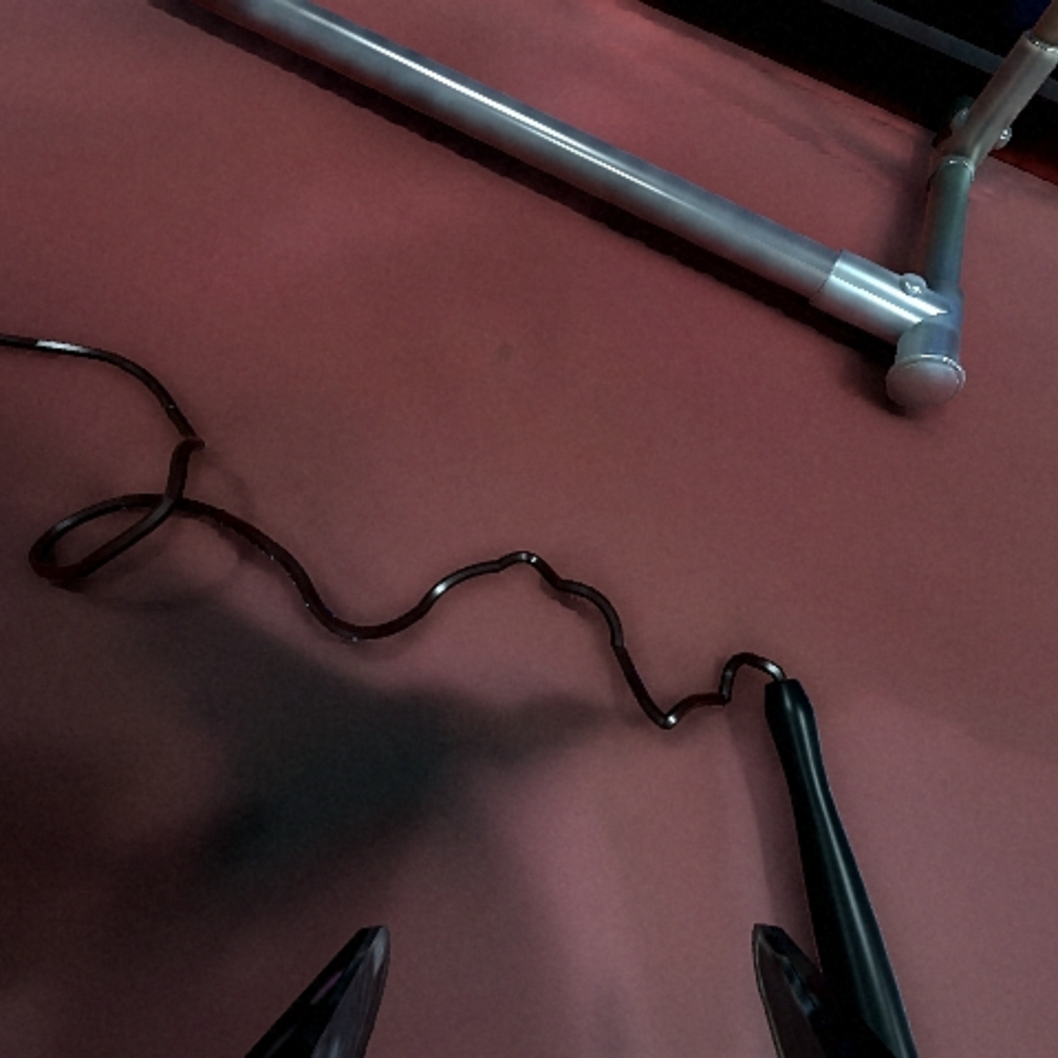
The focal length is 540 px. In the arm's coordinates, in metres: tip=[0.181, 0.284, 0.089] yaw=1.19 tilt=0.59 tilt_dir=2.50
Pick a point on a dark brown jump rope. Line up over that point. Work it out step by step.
Dark brown jump rope: at (682, 708)
Where the gripper would land: (510, 852)
Offset right in the image ≈ 0.052 m
Offset up in the image ≈ 0.041 m
Image right, in the arm's axes = (cos(yaw), sin(yaw)) = (cos(1.19), sin(1.19)) = (0.372, 0.928)
Image up, in the arm's axes = (-sin(yaw), cos(yaw)) = (-0.928, 0.372)
Move = offset right × image right + offset up × image up = 0.052 × (0.372, 0.928) + 0.041 × (-0.928, 0.372) = (-0.019, 0.064) m
Goal = tip + move = (0.181, 0.284) + (-0.019, 0.064) = (0.162, 0.348) m
Length of the move = √((-0.019)² + 0.064²) = 0.067 m
Already lined up (within 0.02 m)? 0.067 ≥ 0.02, so no
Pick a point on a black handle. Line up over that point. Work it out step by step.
Black handle: at (827, 856)
Where the gripper would land: (510, 852)
Offset right in the image ≈ 0.092 m
Offset up in the image ≈ 0.000 m
Image right, in the arm's axes = (cos(yaw), sin(yaw)) = (cos(1.19), sin(1.19)) = (0.372, 0.928)
Image up, in the arm's axes = (-sin(yaw), cos(yaw)) = (-0.928, 0.372)
Move = offset right × image right + offset up × image up = 0.092 × (0.372, 0.928) + 0.000 × (-0.928, 0.372) = (0.034, 0.085) m
Goal = tip + move = (0.181, 0.284) + (0.034, 0.085) = (0.215, 0.369) m
Length of the move = √(0.034² + 0.085²) = 0.092 m
Already lined up (within 0.02 m)? 0.092 ≥ 0.02, so no
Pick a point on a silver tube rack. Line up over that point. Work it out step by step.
Silver tube rack: at (300, 27)
Where the gripper would land: (510, 852)
Offset right in the image ≈ -0.136 m
Offset up in the image ≈ 0.389 m
Image right, in the arm's axes = (cos(yaw), sin(yaw)) = (cos(1.19), sin(1.19)) = (0.372, 0.928)
Image up, in the arm's axes = (-sin(yaw), cos(yaw)) = (-0.928, 0.372)
Move = offset right × image right + offset up × image up = -0.136 × (0.372, 0.928) + 0.389 × (-0.928, 0.372) = (-0.412, 0.018) m
Goal = tip + move = (0.181, 0.284) + (-0.412, 0.018) = (-0.231, 0.302) m
Length of the move = √((-0.412)² + 0.018²) = 0.412 m
Already lined up (within 0.02 m)? 0.412 ≥ 0.02, so no
